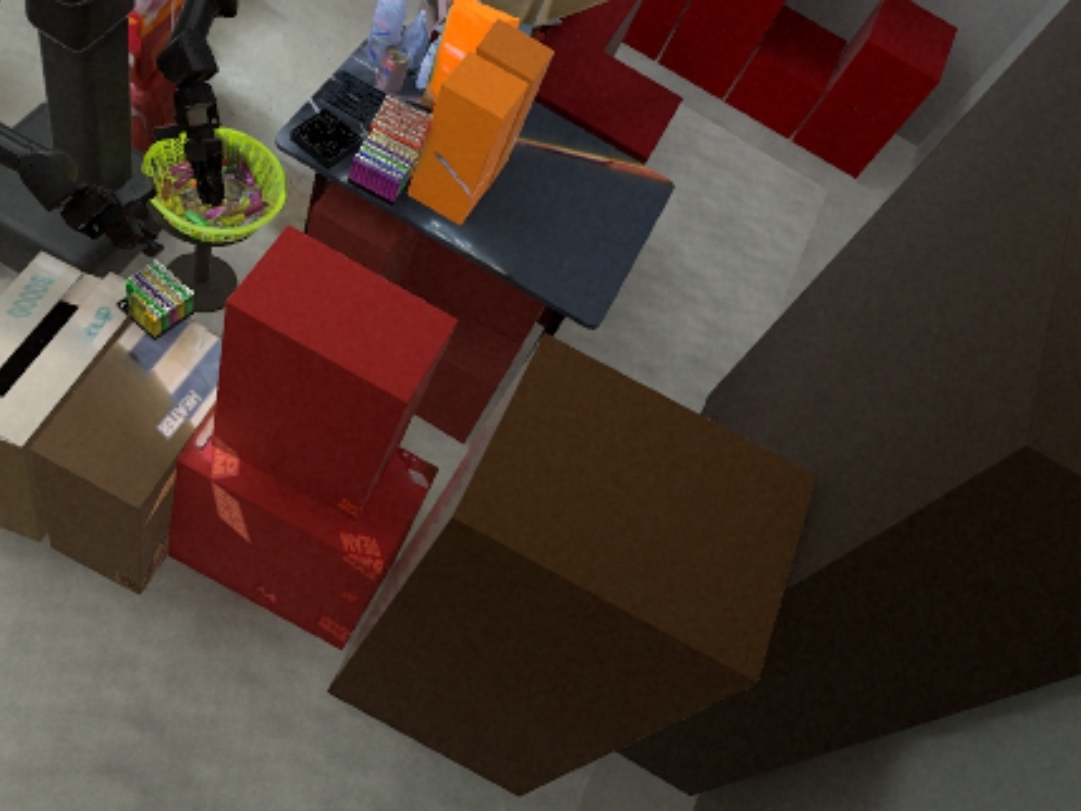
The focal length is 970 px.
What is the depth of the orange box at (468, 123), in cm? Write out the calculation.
Actual size ≈ 35.2 cm
Opposite edges: (433, 211), (493, 64)
Size in the image = √((493 - 433)² + (211 - 64)²) = 159 px
Depth = focal length · actual size / size in the image = 970 · 35.2 / 159 = 214.7 cm
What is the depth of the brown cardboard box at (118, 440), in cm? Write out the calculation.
Actual size ≈ 26.8 cm
Opposite edges: (53, 420), (176, 459)
Size in the image = √((176 - 53)² + (459 - 420)²) = 129 px
Depth = focal length · actual size / size in the image = 970 · 26.8 / 129 = 201.5 cm
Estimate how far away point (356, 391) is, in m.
1.75
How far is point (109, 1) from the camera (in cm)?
208.6
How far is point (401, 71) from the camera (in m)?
2.39
